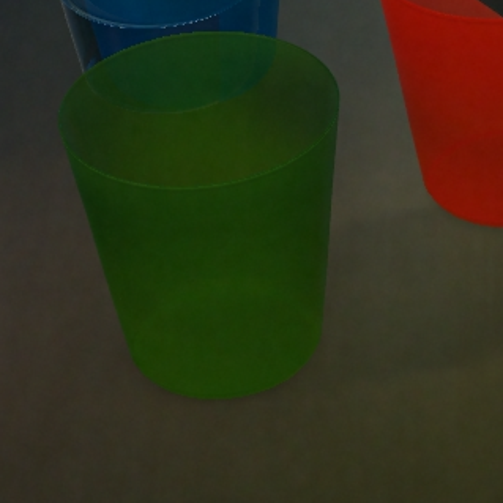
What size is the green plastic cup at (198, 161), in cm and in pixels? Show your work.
Actual size ≈ 10.4 cm
Endpoints: (198, 31), (198, 398)
Size in the image = 398 − 31 = 367 px
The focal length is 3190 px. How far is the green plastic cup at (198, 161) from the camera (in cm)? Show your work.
Depth = focal length × actual size / size in the image = 3190 × 10.4 / 367 = 90.4 cm
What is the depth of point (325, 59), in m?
1.048
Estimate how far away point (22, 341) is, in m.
0.929
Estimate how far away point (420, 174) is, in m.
0.991
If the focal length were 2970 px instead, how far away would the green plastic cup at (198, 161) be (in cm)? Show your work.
Depth = focal length × actual size / size in the image = 2970 × 10.4 / 367 = 84.2 cm
